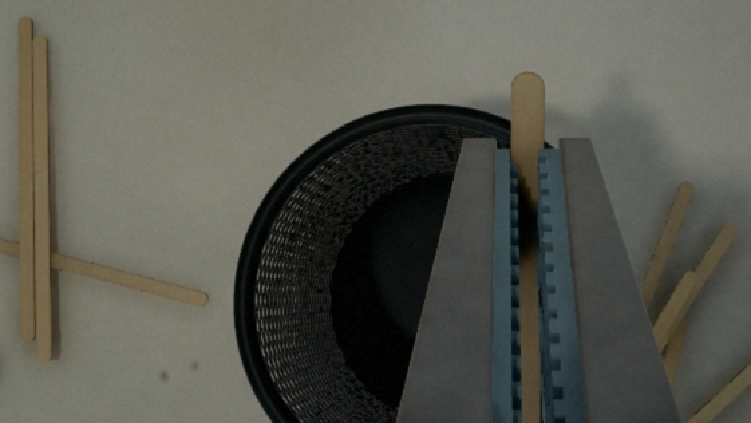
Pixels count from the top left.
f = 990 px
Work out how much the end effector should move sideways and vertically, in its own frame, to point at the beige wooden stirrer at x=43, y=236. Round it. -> left: 15 centimeters / down: 10 centimeters
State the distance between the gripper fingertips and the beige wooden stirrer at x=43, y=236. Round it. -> 24 centimeters
